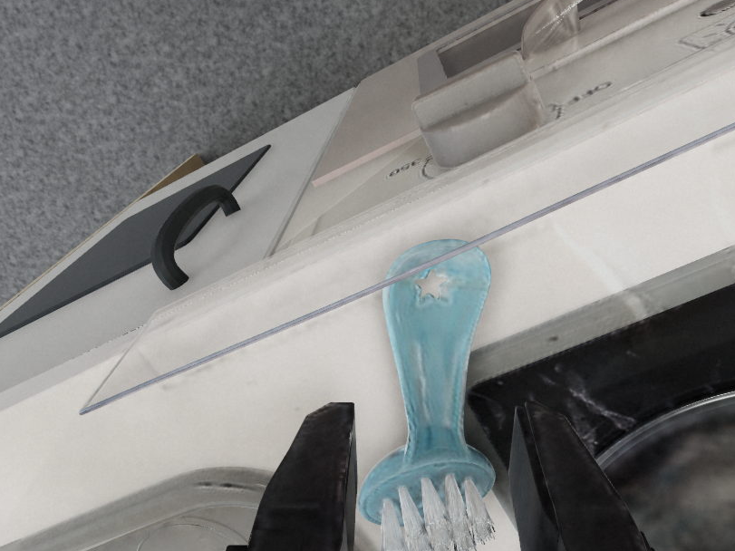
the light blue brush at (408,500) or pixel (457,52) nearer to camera the light blue brush at (408,500)
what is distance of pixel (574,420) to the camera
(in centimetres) 16.9 cm
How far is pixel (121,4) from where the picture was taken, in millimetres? 728 mm
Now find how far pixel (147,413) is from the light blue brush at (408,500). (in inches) 3.3 in
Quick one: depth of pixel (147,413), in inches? 7.2 in
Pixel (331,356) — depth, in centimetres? 16.9 cm
